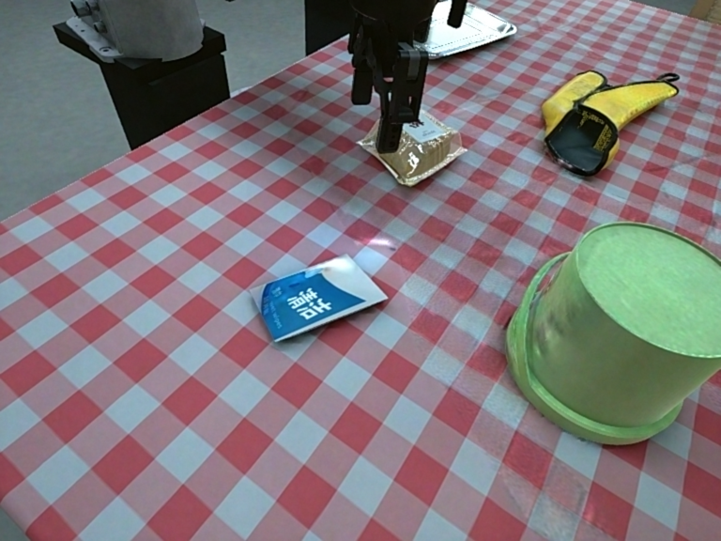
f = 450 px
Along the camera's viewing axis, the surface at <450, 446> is 347mm out.
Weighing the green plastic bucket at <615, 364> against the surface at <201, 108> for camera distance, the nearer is the green plastic bucket at <615, 364>.
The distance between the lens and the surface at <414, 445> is 345mm.
